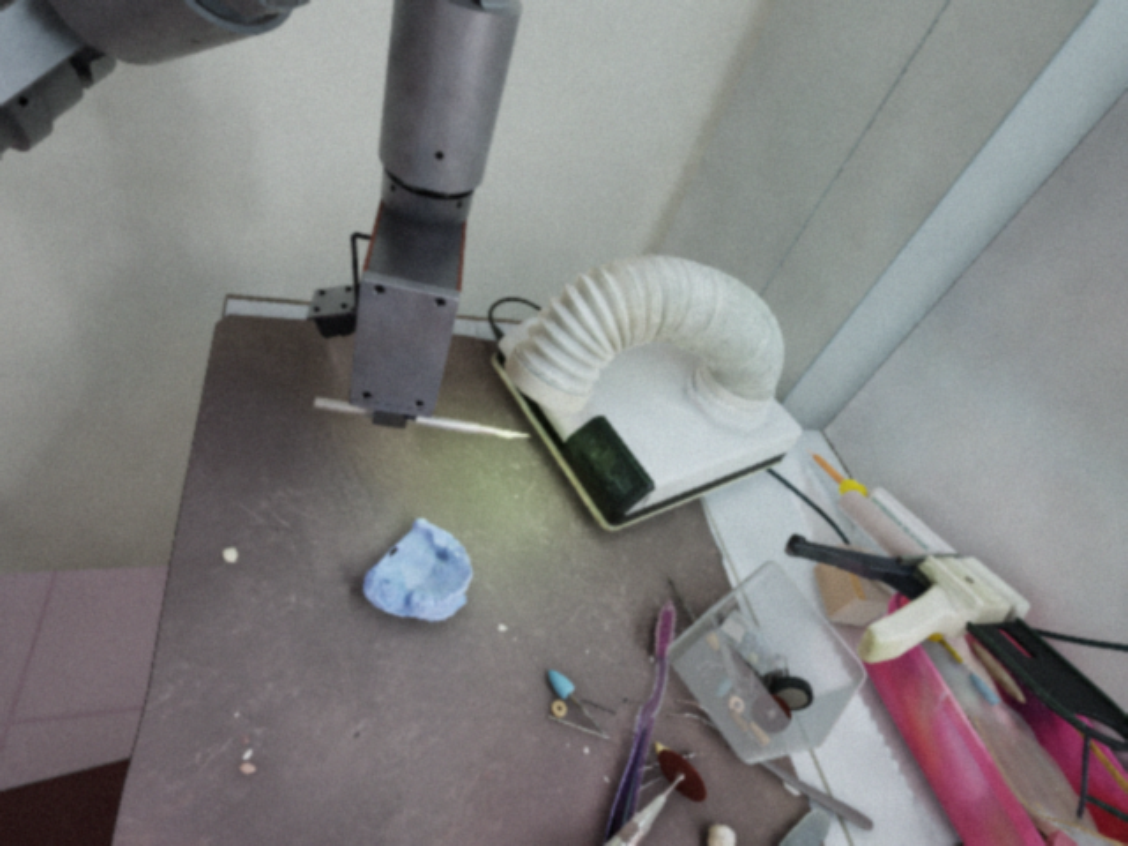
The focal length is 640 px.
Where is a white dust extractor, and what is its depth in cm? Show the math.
Location: (624, 411)
Edges: (548, 446), (772, 313)
Apparent size = √((772 - 548)² + (446 - 313)²) = 261 px
True size ≈ 19.9 cm
Distance from the camera = focal length · true size / apparent size = 640 · 19.9 / 261 = 48.8 cm
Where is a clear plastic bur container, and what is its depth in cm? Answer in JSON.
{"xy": [734, 698], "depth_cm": 39.4}
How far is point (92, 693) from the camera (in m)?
1.007
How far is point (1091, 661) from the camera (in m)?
0.446
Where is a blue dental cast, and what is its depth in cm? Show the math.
Location: (432, 559)
Edges: (393, 613), (458, 541)
Apparent size = √((458 - 393)² + (613 - 541)²) = 97 px
True size ≈ 6.2 cm
Distance from the camera = focal length · true size / apparent size = 640 · 6.2 / 97 = 40.9 cm
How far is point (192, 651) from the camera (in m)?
0.363
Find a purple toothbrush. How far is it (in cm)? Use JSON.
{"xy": [630, 788], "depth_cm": 37.1}
